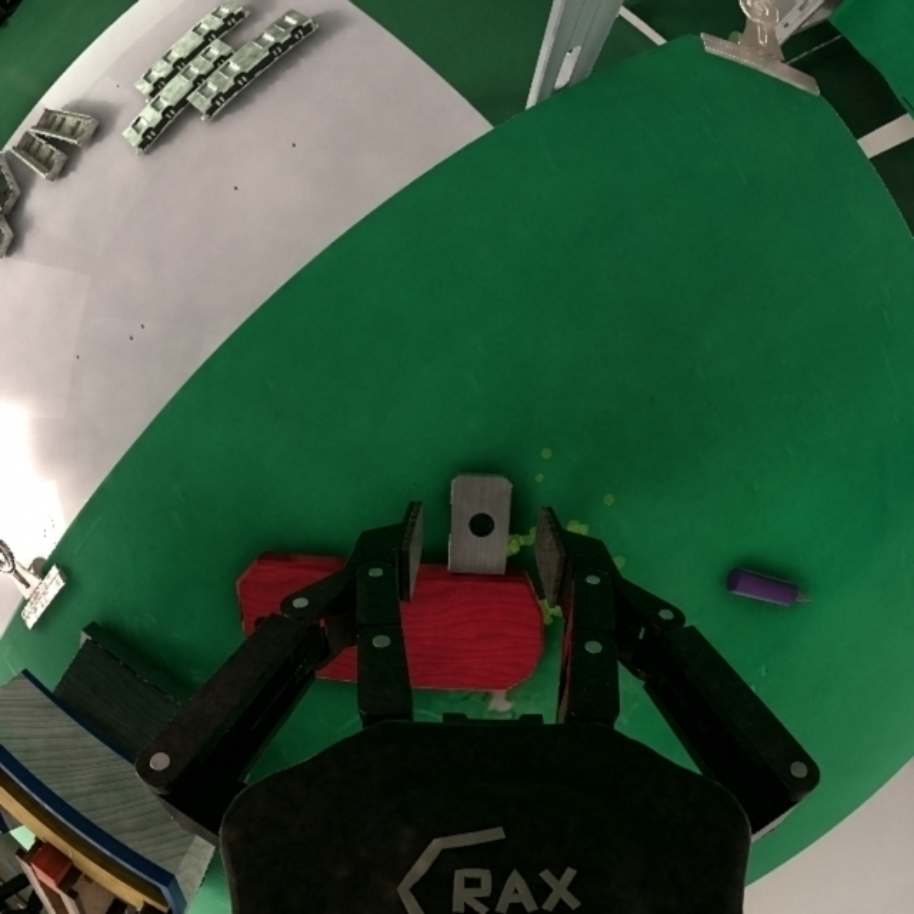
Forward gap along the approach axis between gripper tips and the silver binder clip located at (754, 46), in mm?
About 53 millimetres.

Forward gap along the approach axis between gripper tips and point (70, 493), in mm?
About 115 millimetres.

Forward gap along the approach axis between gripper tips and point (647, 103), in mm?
About 47 millimetres.

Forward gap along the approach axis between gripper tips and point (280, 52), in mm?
About 181 millimetres.

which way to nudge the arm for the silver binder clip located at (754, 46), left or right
Right.

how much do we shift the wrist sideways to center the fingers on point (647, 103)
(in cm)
Right 7.5 centimetres.

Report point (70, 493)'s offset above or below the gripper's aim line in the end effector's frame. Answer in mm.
Down 53 millimetres.

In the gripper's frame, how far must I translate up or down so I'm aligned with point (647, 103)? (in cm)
Up 17.7 centimetres.

